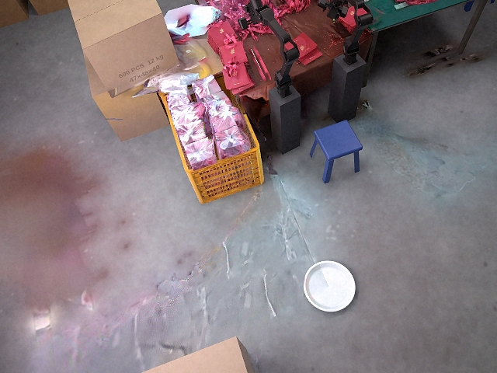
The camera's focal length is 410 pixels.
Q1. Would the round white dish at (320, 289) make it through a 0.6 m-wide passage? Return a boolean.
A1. True

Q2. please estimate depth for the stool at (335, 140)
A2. 2.50 m.

